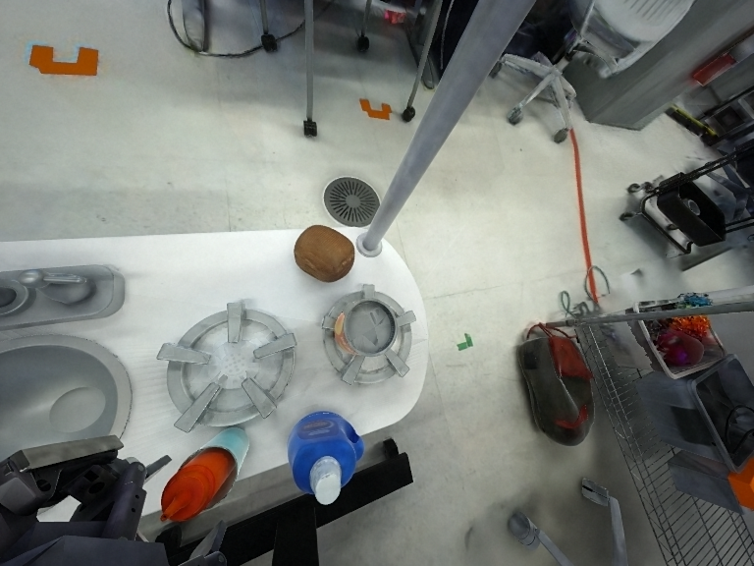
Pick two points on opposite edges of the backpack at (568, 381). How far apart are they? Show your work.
Real size ~ 24.0 cm
Endpoints: (529, 392), (591, 375)
Size in the image = sqrt((591 - 529)**2 + (392 - 375)**2) = 64 px
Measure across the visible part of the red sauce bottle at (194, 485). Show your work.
Real size ~ 3.3 cm
Endpoints: (179, 470), (210, 501)
Size in the image = sqrt((210 - 179)**2 + (501 - 470)**2) = 44 px
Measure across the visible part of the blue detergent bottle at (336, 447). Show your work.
Real size ~ 7.3 cm
Endpoints: (287, 458), (363, 442)
Size in the image = sqrt((363 - 287)**2 + (458 - 442)**2) = 78 px
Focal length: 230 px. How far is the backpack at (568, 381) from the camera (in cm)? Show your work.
Distance = focal length * real size / size in the image = 230 * 24.0 / 64 = 86.2 cm
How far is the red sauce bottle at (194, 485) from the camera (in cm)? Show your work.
Distance = focal length * real size / size in the image = 230 * 3.3 / 44 = 17.2 cm
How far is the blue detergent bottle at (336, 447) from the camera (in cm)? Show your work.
Distance = focal length * real size / size in the image = 230 * 7.3 / 78 = 21.5 cm
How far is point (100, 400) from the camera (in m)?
0.279
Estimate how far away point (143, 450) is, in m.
0.235
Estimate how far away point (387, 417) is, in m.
0.314
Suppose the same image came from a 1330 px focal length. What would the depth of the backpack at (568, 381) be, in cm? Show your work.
Distance = focal length * real size / size in the image = 1330 * 24.0 / 64 = 498.8 cm
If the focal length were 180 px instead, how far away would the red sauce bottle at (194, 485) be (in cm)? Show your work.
Distance = focal length * real size / size in the image = 180 * 3.3 / 44 = 13.5 cm
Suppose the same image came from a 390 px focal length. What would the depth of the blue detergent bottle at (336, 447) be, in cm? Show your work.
Distance = focal length * real size / size in the image = 390 * 7.3 / 78 = 36.5 cm
